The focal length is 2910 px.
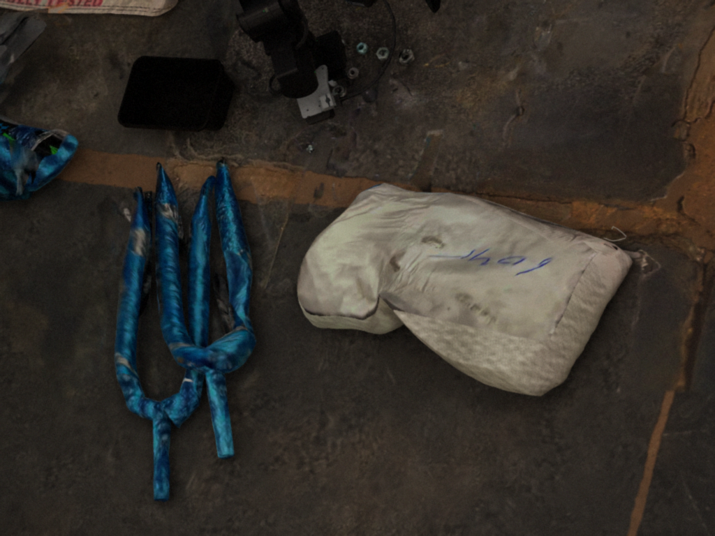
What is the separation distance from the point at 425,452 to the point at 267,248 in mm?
456

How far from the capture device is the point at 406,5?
451.6 cm

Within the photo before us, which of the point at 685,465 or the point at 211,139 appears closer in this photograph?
the point at 685,465

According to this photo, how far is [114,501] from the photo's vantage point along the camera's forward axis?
14.450 ft

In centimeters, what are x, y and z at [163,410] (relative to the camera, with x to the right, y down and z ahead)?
(-29.2, 21.4, 437.8)

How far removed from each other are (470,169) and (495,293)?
0.310 meters

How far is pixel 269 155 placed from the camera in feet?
14.806

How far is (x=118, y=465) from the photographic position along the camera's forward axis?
442.6 cm

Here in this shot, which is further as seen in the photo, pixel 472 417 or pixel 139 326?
pixel 139 326

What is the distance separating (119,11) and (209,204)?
1.525 ft

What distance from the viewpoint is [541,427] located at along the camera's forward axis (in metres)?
4.138

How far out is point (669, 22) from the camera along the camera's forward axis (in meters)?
4.308

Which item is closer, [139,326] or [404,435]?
[404,435]

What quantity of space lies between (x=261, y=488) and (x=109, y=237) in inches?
21.09

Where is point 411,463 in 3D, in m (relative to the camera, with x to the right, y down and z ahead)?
(0.078, 0.282, 4.207)

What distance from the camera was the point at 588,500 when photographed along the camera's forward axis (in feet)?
13.337

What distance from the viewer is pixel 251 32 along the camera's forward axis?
14.016 ft
